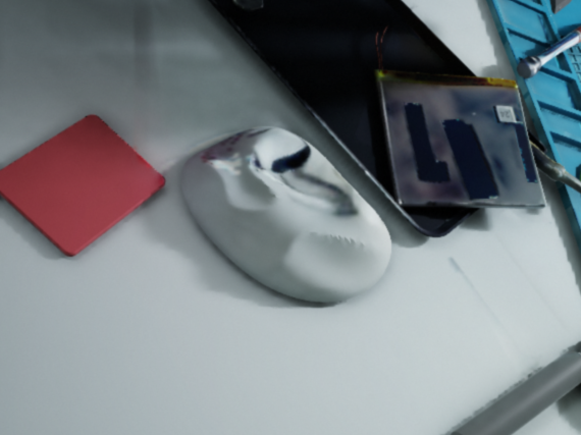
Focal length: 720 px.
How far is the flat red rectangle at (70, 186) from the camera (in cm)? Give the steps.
Actual span ≈ 6.3 cm
Edges: (27, 220), (127, 143)
Apparent span = √((127 - 27)² + (220 - 143)²) = 126 px
Depth = focal length × actual span / apparent span = 720 × 6.3 / 126 = 36.0 cm
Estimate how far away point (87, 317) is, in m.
0.33
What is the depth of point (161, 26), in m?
0.40
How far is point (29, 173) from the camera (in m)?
0.34
